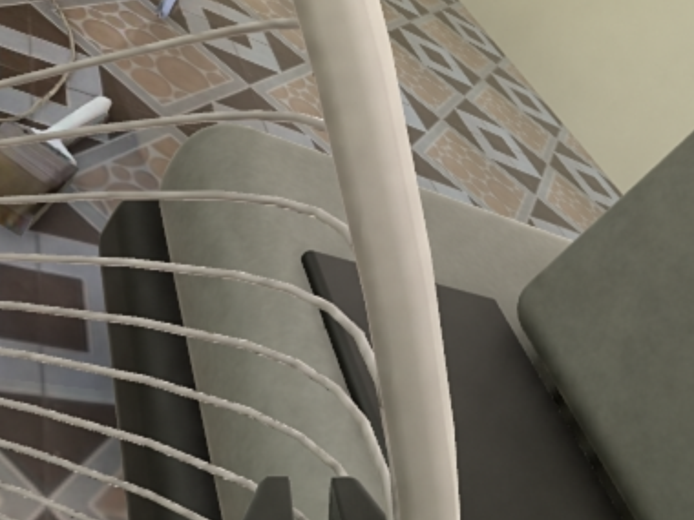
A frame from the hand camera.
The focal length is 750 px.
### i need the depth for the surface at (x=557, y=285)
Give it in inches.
I'd estimate 16.8 inches.

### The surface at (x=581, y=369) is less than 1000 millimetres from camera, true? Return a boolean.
True

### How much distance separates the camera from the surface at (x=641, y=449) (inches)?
The camera is 14.7 inches from the surface at (x=641, y=449).

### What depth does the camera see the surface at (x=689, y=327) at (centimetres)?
Estimated at 36.8 centimetres.

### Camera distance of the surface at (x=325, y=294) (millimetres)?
The depth is 378 millimetres.

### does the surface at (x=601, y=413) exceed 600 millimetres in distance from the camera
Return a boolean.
False

